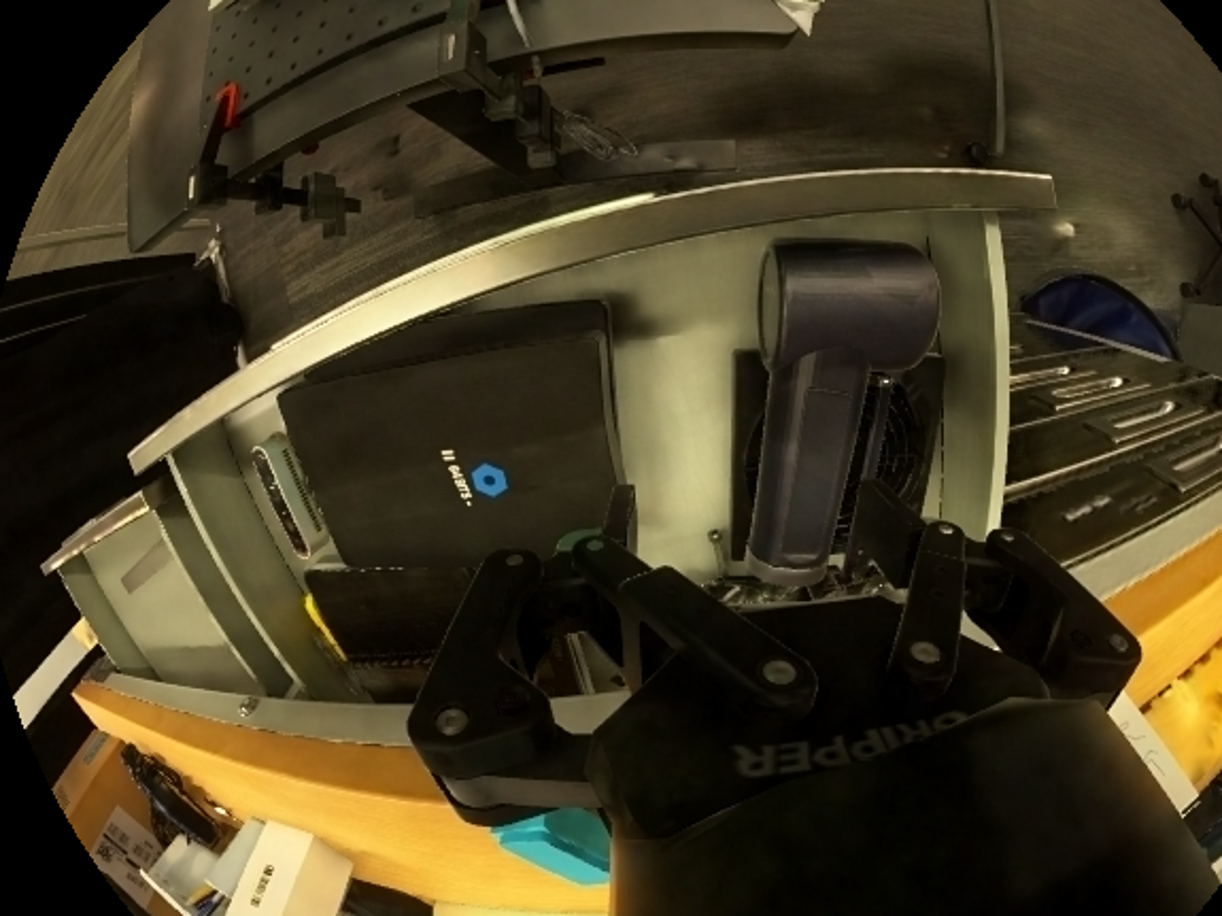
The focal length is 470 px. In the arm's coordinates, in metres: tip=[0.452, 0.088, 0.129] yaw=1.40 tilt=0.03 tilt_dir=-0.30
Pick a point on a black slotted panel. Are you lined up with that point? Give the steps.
Black slotted panel: at (1063, 455)
Going straight down, the gripper lands at: (715, 414)
Error right in the picture ≈ 0.313 m
Error up in the picture ≈ -0.037 m
Picture right, in the arm's axes = (cos(yaw), sin(yaw)) = (cos(1.40), sin(1.40)) = (0.170, 0.985)
Picture up, in the arm's axes = (-sin(yaw), cos(yaw)) = (-0.985, 0.170)
Move = error right × picture right + error up × picture up = 0.313 × (0.170, 0.985) + (-0.037) × (-0.985, 0.170) = (0.090, 0.302) m
Target = tip + move = (0.452, 0.088) + (0.090, 0.302) = (0.542, 0.390) m
Distance to move = √(0.090² + 0.302²) = 0.315 m
Lined up (within 0.02 m)? 0.315 ≥ 0.02, so no
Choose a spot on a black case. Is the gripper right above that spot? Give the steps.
Black case: at (440, 430)
Going straight down, the gripper lands at: (715, 414)
Error right in the picture ≈ -0.140 m
Error up in the picture ≈ 0.008 m, after correcting for the viewing angle (in raw pixels, the point is below the landing spot)
Picture right, in the arm's axes = (cos(yaw), sin(yaw)) = (cos(1.40), sin(1.40)) = (0.170, 0.985)
Picture up, in the arm's axes = (-sin(yaw), cos(yaw)) = (-0.985, 0.170)
Move = error right × picture right + error up × picture up = -0.140 × (0.170, 0.985) + 0.008 × (-0.985, 0.170) = (-0.032, -0.137) m
Target = tip + move = (0.452, 0.088) + (-0.032, -0.137) = (0.420, -0.049) m
Distance to move = √((-0.032)² + (-0.137)²) = 0.141 m
Lined up (within 0.02 m)? 0.141 ≥ 0.02, so no
